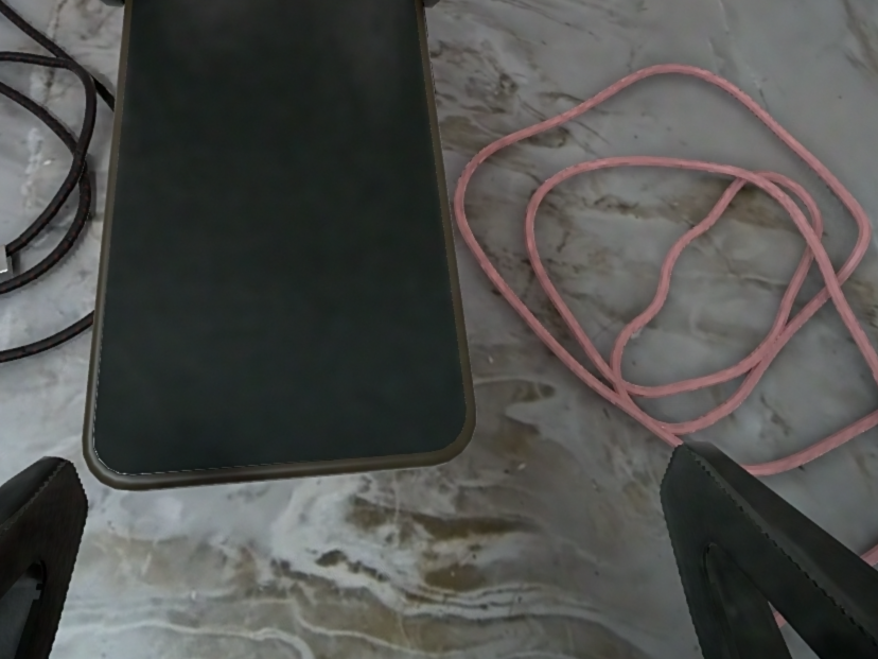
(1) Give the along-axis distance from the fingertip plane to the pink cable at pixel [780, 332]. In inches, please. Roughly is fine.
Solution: 5 in
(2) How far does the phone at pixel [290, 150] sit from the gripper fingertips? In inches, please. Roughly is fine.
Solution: 3 in
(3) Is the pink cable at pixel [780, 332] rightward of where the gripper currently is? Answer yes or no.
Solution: yes
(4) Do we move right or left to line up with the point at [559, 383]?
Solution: right
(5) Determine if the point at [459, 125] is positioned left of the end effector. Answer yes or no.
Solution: no
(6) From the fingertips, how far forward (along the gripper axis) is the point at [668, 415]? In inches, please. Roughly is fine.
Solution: 4 in
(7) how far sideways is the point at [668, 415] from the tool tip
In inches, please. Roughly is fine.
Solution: 4 in right
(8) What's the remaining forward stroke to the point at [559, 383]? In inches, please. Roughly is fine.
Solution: 4 in
